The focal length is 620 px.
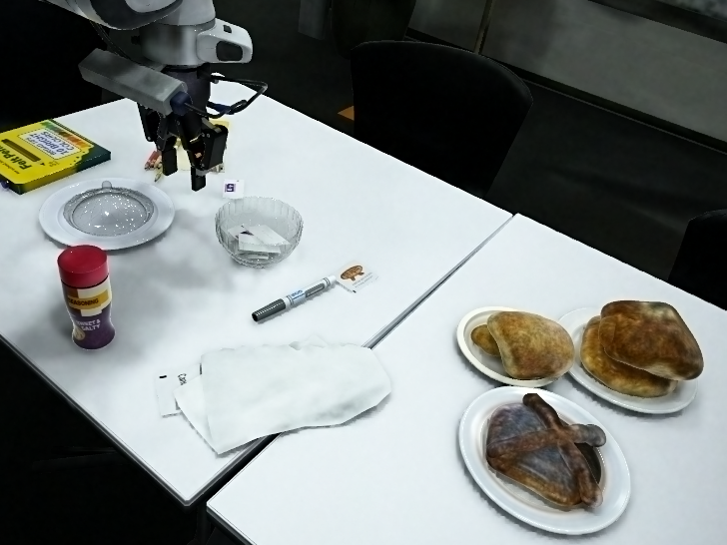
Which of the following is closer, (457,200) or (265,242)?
(265,242)

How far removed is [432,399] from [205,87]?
0.471 m

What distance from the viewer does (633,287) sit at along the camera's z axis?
99.4 centimetres

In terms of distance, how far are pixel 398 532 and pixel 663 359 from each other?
0.386 metres

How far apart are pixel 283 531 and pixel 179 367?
23.4cm

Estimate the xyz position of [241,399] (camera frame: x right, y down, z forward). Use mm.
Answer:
(-137, 142, 693)

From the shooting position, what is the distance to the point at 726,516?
0.684m

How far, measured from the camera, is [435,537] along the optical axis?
1.995 feet

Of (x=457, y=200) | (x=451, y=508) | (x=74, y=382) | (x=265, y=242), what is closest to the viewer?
(x=451, y=508)

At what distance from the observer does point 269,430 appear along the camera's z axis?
66.1 cm

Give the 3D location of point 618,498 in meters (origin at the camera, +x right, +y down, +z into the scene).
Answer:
(0.268, 0.238, 0.666)

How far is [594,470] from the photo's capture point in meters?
0.674

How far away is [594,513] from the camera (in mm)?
649

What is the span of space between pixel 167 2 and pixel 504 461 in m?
0.594

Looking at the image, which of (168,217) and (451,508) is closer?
(451,508)

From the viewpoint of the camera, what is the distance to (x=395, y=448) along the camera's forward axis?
68.2cm

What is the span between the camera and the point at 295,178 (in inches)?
43.12
